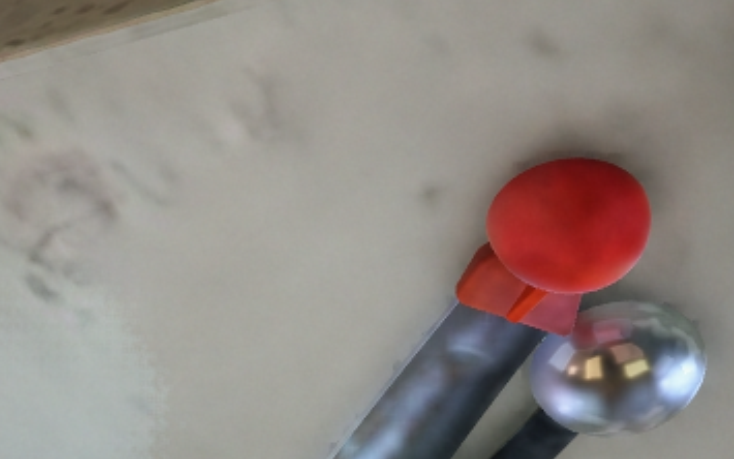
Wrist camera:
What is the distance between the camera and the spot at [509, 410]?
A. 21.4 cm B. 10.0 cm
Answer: A
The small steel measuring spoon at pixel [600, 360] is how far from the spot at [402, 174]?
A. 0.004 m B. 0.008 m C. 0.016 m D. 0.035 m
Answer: D
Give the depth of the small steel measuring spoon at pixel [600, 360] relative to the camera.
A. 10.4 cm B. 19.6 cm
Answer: B
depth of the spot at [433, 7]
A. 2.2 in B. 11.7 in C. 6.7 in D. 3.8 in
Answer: C
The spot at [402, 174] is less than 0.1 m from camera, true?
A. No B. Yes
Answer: A
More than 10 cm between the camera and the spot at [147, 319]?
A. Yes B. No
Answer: A
